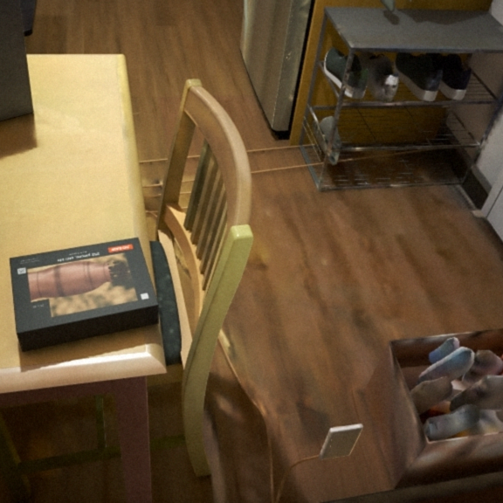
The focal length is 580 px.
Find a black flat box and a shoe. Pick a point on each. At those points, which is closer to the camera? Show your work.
Black flat box: pixel (76, 298), depth ≈ 83.2 cm
Shoe: pixel (421, 82), depth ≈ 212.3 cm
Comparison: 83.2 < 212.3
Answer: black flat box
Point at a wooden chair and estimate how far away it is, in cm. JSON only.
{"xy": [222, 225], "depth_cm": 108.1}
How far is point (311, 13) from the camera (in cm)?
217.5
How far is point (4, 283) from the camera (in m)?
0.898
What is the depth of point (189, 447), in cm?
136.5
